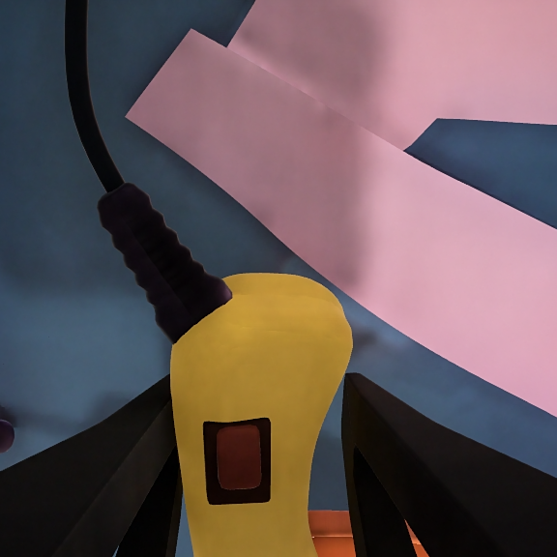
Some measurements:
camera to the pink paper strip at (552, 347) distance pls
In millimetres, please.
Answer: I'd say 158 millimeters.
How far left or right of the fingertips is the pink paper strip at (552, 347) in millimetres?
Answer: I'd say 72 millimeters to the right.
